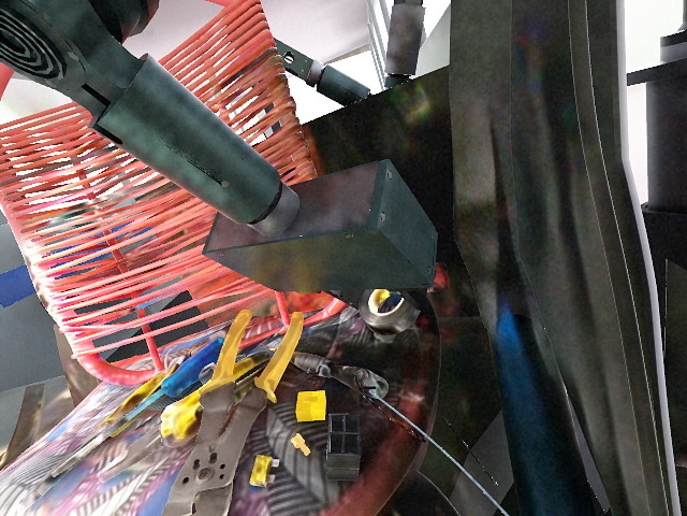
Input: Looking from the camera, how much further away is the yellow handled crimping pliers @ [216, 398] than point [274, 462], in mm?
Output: 46
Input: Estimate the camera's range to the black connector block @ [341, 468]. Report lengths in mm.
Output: 208
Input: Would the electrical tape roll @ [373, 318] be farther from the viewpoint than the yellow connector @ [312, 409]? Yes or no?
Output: yes
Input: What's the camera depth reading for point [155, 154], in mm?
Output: 140
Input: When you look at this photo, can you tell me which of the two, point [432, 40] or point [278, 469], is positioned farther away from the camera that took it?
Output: point [432, 40]
